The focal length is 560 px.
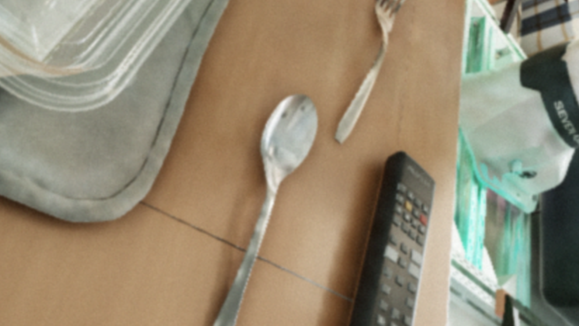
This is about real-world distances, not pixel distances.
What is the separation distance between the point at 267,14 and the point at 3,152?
192 mm

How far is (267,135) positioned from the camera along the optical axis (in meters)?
0.33

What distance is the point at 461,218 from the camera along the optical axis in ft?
2.17

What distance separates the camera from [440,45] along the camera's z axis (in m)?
0.52

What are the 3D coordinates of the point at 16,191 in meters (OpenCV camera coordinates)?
(-0.104, 0.012, 0.231)

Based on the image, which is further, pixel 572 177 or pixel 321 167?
pixel 572 177

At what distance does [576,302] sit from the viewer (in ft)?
2.48

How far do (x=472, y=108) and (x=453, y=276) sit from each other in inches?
8.56

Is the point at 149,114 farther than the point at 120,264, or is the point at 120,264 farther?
the point at 149,114

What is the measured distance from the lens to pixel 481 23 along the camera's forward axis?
856 millimetres

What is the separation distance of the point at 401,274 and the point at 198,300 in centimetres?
13.8

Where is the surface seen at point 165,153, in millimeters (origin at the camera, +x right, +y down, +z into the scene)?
(-58, -4, 280)

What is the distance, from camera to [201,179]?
299 mm

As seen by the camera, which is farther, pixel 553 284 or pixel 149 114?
pixel 553 284

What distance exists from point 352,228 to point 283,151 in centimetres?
7.1

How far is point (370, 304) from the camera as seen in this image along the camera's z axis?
0.33 meters

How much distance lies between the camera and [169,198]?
283mm
